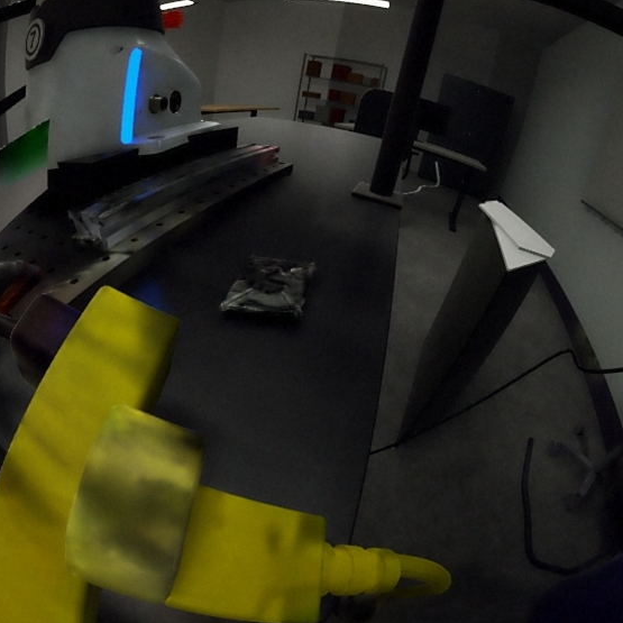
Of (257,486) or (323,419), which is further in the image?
(323,419)

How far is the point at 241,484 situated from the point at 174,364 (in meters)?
0.058

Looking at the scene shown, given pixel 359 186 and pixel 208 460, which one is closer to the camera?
pixel 208 460

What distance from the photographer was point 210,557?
0.160ft

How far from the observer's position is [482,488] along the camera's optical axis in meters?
0.887

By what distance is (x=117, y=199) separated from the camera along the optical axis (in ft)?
0.557

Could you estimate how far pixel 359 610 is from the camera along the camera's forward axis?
0.200 m

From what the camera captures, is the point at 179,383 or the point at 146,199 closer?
the point at 179,383

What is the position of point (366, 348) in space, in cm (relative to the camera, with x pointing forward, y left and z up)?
(14.7, -2.6, -1.8)

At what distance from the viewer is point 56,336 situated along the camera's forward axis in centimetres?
6.6

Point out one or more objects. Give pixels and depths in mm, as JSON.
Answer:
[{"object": "white panel", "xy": [505, 218], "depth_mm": 849}, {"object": "clear plastic wrapper", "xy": [258, 289], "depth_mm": 161}, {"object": "yellow cord", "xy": [430, 568], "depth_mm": 84}]

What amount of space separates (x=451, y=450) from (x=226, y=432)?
1.165m

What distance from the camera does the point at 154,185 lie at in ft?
0.642

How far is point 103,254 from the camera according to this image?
0.154 m

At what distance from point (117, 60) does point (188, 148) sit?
4.33 inches

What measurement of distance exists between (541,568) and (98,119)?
144.5 cm

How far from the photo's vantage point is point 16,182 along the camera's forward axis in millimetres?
102

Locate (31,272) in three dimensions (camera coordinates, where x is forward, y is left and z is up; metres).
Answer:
(0.121, 0.150, 0.021)
